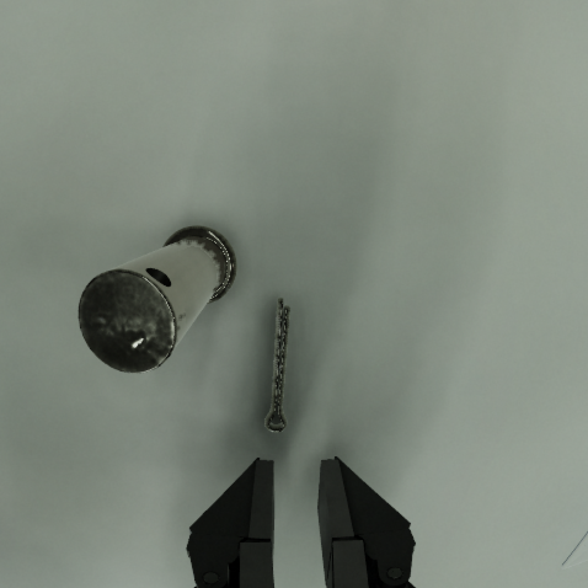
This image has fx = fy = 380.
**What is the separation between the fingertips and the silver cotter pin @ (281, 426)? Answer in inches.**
1.0 in

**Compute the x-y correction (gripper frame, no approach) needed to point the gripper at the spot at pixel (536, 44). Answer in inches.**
4.0 in to the right, 6.7 in up

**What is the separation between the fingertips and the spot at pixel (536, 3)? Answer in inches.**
8.6 in

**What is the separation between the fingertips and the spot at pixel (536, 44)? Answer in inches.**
7.8 in

